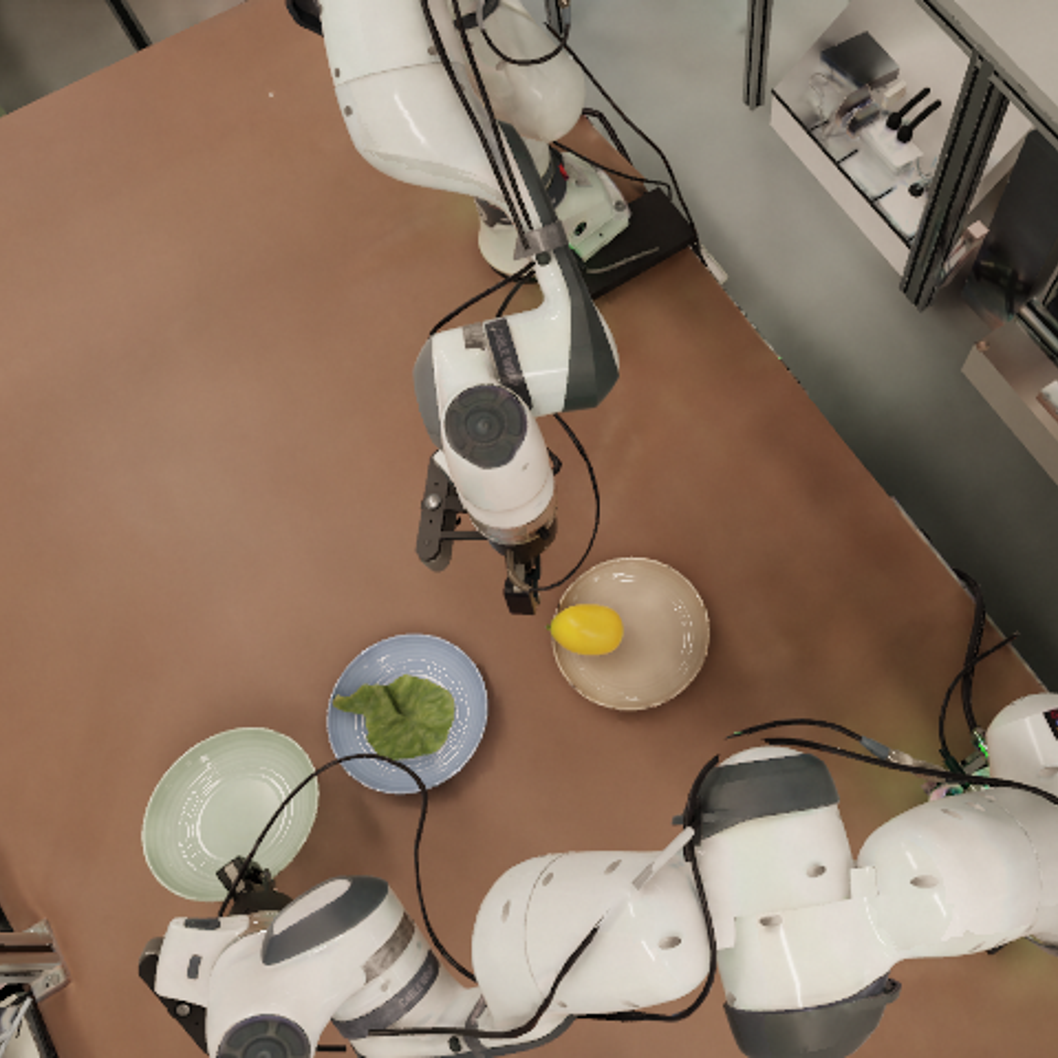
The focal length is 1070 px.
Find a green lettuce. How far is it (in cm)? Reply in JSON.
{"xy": [397, 717], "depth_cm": 134.2}
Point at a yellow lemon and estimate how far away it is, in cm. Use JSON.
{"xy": [598, 629], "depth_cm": 131.9}
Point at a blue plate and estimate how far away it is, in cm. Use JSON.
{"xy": [408, 649], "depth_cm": 137.2}
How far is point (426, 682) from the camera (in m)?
1.362
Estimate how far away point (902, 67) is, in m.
2.518
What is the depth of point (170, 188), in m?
1.656
